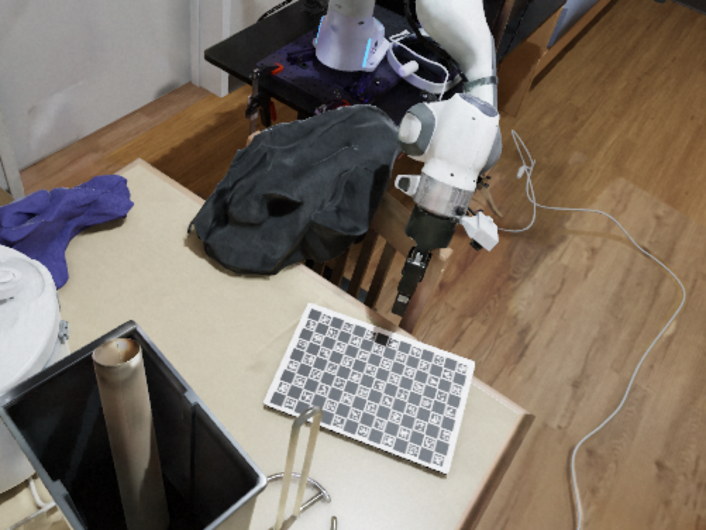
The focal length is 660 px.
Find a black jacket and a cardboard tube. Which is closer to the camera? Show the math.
Black jacket: at (307, 199), depth ≈ 115.4 cm
Cardboard tube: at (154, 516), depth ≈ 70.9 cm
Comparison: 70.9 < 115.4
Closer: cardboard tube
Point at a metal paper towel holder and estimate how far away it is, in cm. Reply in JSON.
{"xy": [298, 510], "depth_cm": 89.9}
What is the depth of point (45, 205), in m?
1.116
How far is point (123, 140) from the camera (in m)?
2.534
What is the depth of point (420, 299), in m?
1.229
